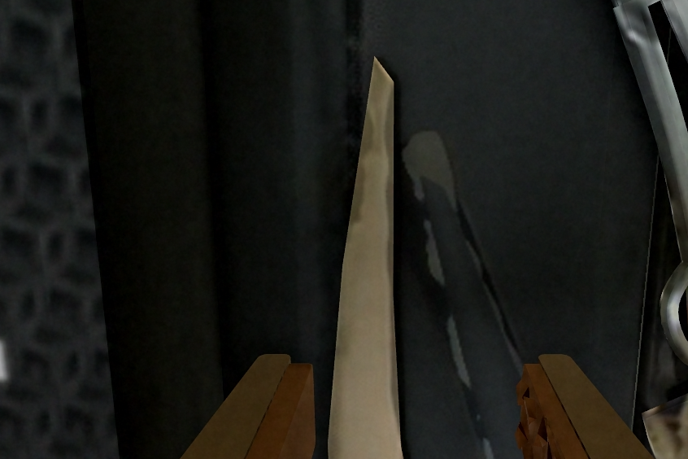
### does the gripper's pointing line pass within 3 cm of the spot at (145, 86)
no

### Which is closer, the beige tapered strip near (365, 405) or the spot at (292, 35), to the gripper fingertips? Reply in plain English.
Should be the beige tapered strip near (365, 405).

### Tell me the sideways offset of the spot at (524, 181) relative to the end effector. Roughly is fine. Reply in plain English.
2 cm right.

### What's the approach distance from the fingertips to the spot at (524, 181)? Roughly is fine. Reply in plain English.
Approx. 3 cm.

### In its own camera frame, must the tool tip rise or drop to point straight at the spot at (524, 181)? Reply in plain English.
Direction: up.

